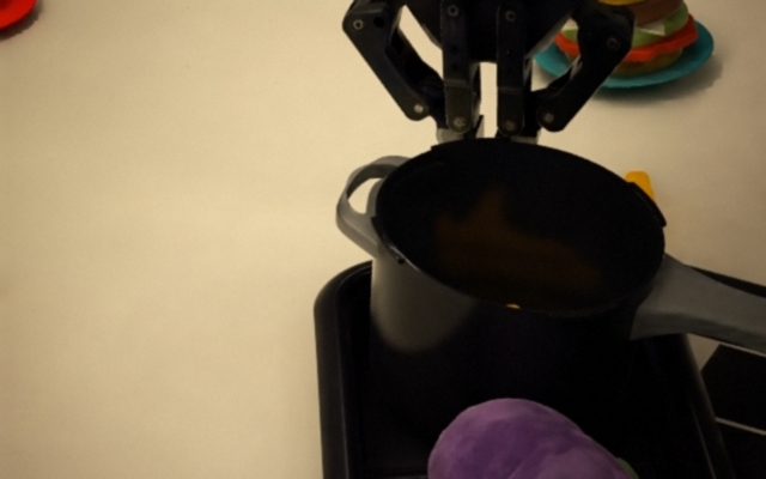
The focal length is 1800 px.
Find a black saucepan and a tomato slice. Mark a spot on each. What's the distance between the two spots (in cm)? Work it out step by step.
Black saucepan: at (450, 206), depth ≈ 76.2 cm
Tomato slice: at (666, 47), depth ≈ 97.0 cm
Gap across the image ≈ 15.3 cm
Depth gap = 97.0 - 76.2 = 20.8 cm
Total distance = sqrt(gap across the image^2 + depth gap^2) = sqrt(15.3^2 + 20.8^2) = 25.8 cm
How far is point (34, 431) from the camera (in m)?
0.74
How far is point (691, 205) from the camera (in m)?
0.88
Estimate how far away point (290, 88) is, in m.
0.99
